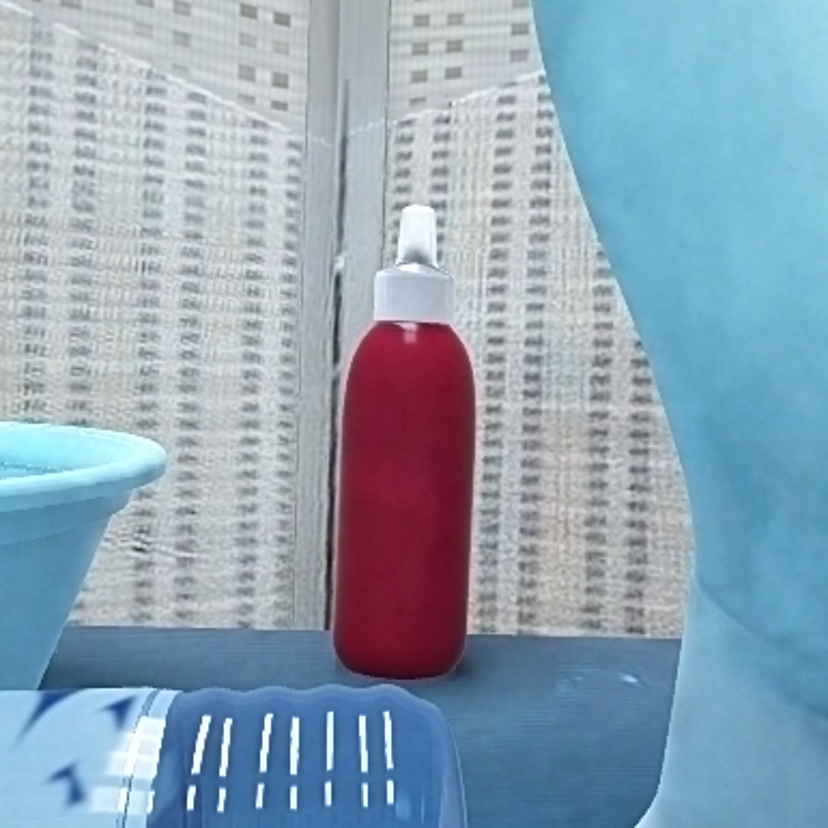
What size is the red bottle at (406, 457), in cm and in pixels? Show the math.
Physical size ≈ 13.6 cm
Opposite edges: (397, 679), (413, 322)
Size in the image = √((413 - 397)² + (679 - 322)²) = 357 px
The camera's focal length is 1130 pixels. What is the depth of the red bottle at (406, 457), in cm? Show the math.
Depth = focal length · physical size / size in the image = 1130 · 13.6 / 357 = 43.0 cm
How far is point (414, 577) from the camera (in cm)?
42.6
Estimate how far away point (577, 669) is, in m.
0.457
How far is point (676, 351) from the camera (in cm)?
13.2
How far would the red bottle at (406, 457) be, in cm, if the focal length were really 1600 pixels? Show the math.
Depth = focal length · physical size / size in the image = 1600 · 13.6 / 357 = 61.0 cm
